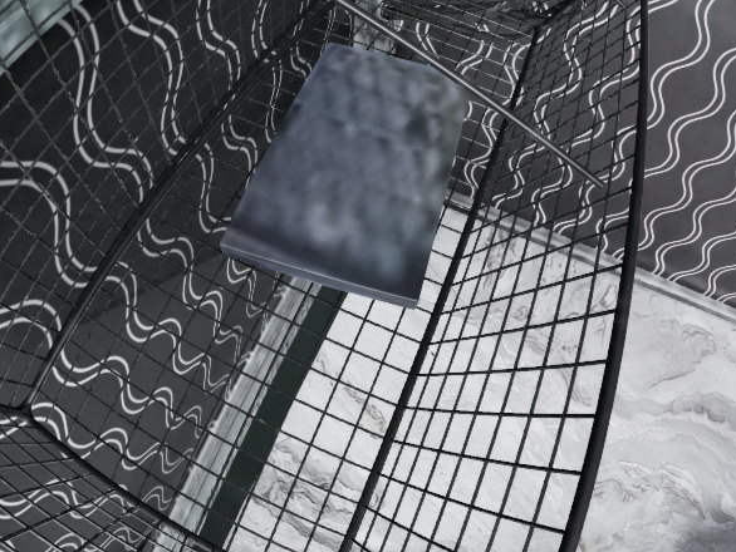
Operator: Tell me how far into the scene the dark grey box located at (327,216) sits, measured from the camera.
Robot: 17.2 centimetres
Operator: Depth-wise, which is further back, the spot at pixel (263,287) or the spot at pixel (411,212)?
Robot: the spot at pixel (263,287)
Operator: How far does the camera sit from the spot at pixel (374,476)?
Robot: 14.4 centimetres
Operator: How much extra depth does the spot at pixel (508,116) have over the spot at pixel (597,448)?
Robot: 3.7 centimetres
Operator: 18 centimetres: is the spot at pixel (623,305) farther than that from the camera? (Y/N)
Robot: N
